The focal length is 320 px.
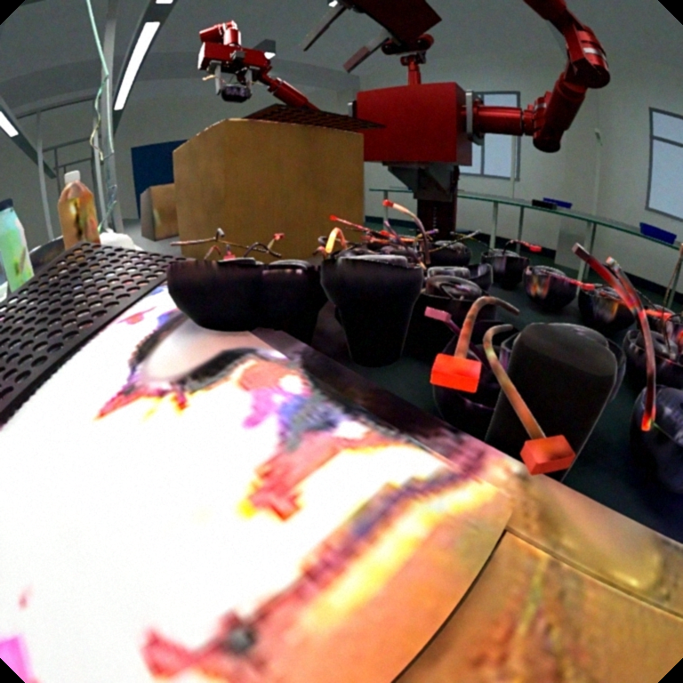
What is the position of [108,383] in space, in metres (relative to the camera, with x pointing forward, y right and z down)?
(0.140, -0.125, 0.023)

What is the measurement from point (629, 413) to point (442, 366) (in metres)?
0.210

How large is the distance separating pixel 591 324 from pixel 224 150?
501 mm

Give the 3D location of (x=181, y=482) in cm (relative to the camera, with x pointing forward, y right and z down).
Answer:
(9.1, -5.3, 4.7)

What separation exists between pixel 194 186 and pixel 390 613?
590mm

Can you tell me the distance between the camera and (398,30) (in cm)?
31.3

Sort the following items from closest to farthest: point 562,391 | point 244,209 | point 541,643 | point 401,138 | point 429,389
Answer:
point 541,643 → point 562,391 → point 429,389 → point 244,209 → point 401,138

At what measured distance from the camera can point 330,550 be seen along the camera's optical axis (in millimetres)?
73

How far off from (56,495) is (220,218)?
0.411 meters

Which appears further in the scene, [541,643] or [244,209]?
[244,209]

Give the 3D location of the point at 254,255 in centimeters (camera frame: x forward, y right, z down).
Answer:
(45.4, -12.9, -12.8)

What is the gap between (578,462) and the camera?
13.7 centimetres

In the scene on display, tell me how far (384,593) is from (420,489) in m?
0.037

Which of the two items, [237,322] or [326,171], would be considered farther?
[326,171]

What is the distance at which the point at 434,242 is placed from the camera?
1085 mm

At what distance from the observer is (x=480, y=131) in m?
0.669

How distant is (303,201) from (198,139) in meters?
0.208

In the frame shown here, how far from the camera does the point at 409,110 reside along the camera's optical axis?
69.6cm

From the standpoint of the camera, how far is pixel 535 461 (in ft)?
0.179

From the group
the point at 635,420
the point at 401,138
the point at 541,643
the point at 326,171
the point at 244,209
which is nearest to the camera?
the point at 541,643

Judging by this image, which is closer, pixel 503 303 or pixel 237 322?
pixel 503 303

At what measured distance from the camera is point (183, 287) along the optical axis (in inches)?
6.65

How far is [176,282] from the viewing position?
16.9cm
